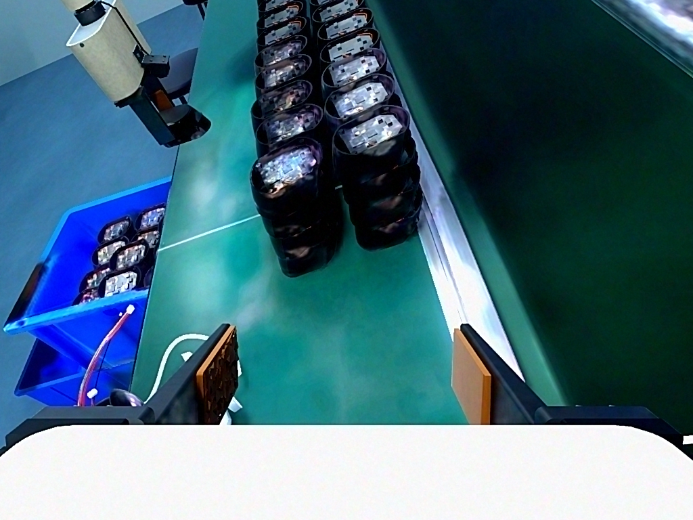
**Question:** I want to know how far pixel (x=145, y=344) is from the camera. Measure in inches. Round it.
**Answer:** 24 in.

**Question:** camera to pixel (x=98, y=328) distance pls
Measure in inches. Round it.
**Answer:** 37 in.

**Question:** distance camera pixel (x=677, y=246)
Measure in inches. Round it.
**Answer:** 18 in.

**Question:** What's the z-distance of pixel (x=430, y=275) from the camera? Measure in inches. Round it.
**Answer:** 21 in.

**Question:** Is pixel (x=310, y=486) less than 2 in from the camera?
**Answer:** No.

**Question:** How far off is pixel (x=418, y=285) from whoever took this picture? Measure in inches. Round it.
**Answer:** 21 in.

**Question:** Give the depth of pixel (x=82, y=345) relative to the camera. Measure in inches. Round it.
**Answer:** 39 in.

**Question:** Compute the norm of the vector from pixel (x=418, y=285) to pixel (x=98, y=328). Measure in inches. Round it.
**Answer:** 26 in.

